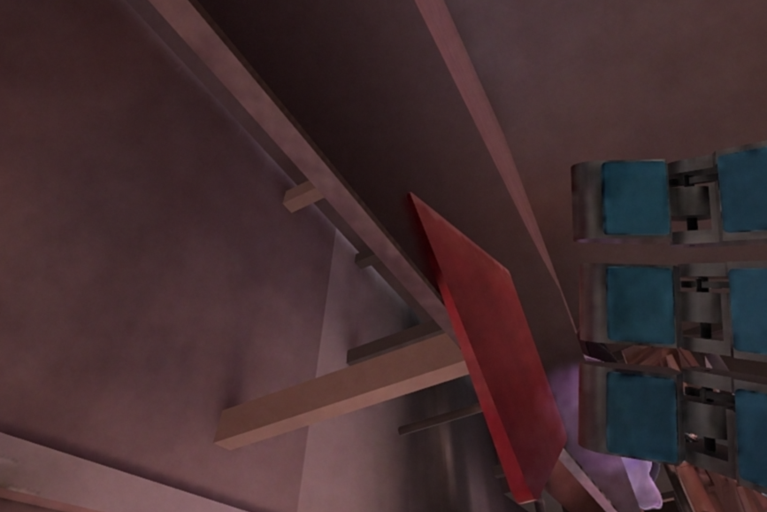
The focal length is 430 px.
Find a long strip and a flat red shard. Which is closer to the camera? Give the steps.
Long strip: pixel (45, 471), depth ≈ 63.3 cm
Flat red shard: pixel (503, 330), depth ≈ 13.8 cm
Compare the depths: 13.8 < 63.3
Closer to the camera: flat red shard
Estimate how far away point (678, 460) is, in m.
0.121
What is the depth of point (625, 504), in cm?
29.7
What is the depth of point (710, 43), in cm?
143.3
